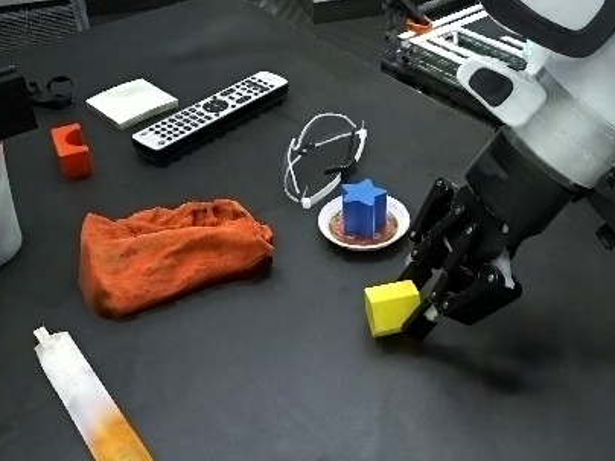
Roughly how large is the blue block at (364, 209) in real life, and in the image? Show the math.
Actual size ~ 5.4 cm
Edge pixels: (364, 179), (364, 237)
Apparent size = 237 - 179 = 58 px
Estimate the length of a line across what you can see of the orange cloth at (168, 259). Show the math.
Actual size ~ 16.9 cm
Edge pixels: (79, 269), (273, 248)
Apparent size = sqrt((273 - 79)**2 + (269 - 248)**2) = 195 px
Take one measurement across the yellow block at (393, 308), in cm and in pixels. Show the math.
Actual size ~ 3.9 cm
Edge pixels: (389, 284), (398, 331)
Apparent size = sqrt((398 - 389)**2 + (331 - 284)**2) = 48 px
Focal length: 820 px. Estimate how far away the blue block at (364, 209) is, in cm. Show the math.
Depth = focal length * actual size / apparent size = 820 * 5.4 / 58 = 76.3 cm
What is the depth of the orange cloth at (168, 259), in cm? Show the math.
Depth = focal length * actual size / apparent size = 820 * 16.9 / 195 = 71.1 cm
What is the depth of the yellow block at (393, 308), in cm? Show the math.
Depth = focal length * actual size / apparent size = 820 * 3.9 / 48 = 66.6 cm
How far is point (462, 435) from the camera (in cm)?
58.9
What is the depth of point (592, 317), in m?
0.687
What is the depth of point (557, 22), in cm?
53.2
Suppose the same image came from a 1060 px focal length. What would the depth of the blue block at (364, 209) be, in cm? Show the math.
Depth = focal length * actual size / apparent size = 1060 * 5.4 / 58 = 98.7 cm
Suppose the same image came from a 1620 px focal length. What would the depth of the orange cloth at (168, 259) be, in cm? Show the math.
Depth = focal length * actual size / apparent size = 1620 * 16.9 / 195 = 140.4 cm
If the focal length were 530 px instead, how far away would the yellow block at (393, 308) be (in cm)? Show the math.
Depth = focal length * actual size / apparent size = 530 * 3.9 / 48 = 43.1 cm
